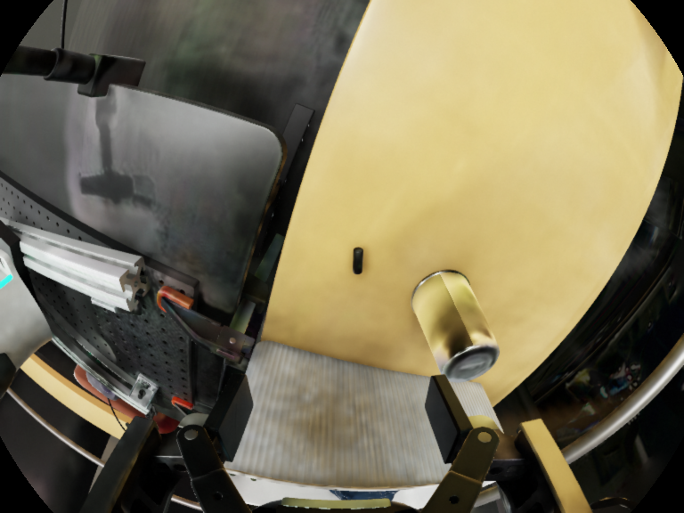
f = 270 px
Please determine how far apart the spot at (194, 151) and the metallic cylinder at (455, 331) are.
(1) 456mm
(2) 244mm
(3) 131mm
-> (2)
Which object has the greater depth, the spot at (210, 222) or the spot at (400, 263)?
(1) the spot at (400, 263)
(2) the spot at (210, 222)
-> (1)
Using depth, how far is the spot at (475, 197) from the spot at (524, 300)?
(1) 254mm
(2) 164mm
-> (2)
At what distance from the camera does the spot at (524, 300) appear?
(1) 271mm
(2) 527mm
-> (1)
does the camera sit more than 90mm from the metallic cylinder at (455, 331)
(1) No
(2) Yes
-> (2)
